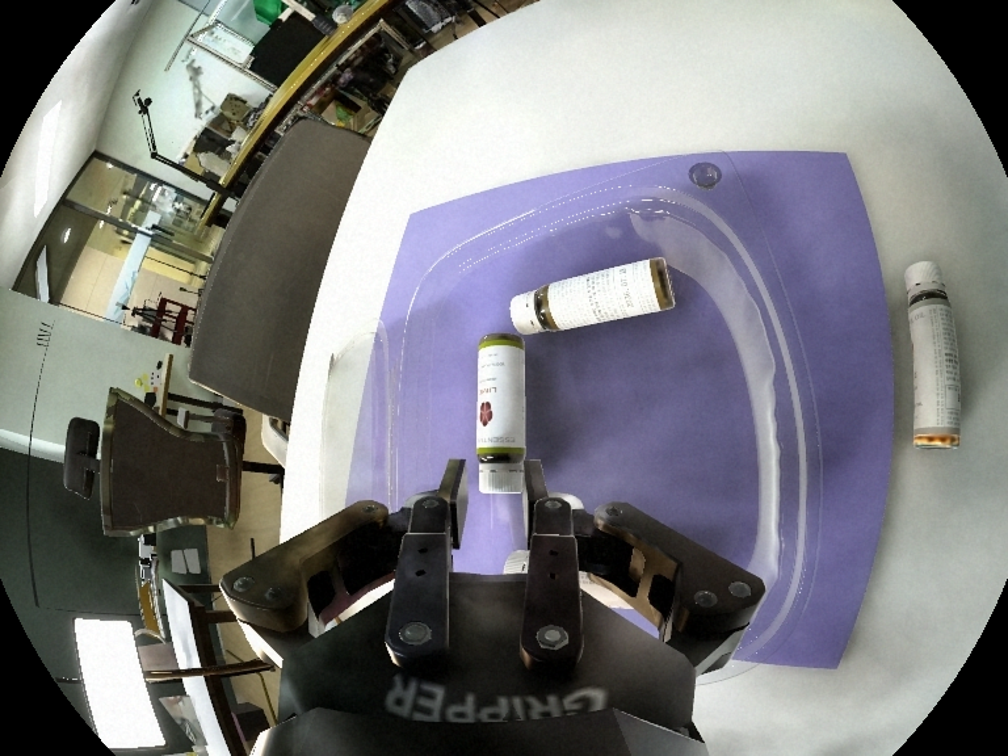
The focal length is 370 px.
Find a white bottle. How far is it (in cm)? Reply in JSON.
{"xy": [503, 407], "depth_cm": 17.4}
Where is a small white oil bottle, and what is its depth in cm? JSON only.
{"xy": [920, 315], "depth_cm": 8.2}
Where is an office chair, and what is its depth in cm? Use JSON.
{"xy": [162, 453], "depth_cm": 91.9}
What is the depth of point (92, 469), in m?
0.673
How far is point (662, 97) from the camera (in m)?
0.191
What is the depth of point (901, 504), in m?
0.086
